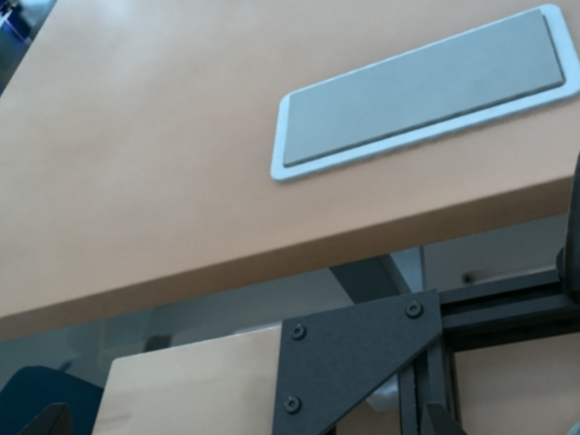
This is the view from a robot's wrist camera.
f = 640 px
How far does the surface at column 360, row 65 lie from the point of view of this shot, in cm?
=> The z-distance from the camera to the surface at column 360, row 65 is 43.3 cm.
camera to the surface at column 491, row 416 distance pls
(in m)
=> The surface at column 491, row 416 appears at a camera distance of 0.250 m.
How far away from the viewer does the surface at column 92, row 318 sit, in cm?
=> The z-distance from the camera to the surface at column 92, row 318 is 43.0 cm.
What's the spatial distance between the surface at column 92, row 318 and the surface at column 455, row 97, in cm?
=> The vector from the surface at column 92, row 318 to the surface at column 455, row 97 has a length of 27.4 cm.
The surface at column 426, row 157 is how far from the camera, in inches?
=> Seen from the camera, the surface at column 426, row 157 lies at a depth of 13.8 in.
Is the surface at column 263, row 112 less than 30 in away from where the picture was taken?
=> yes
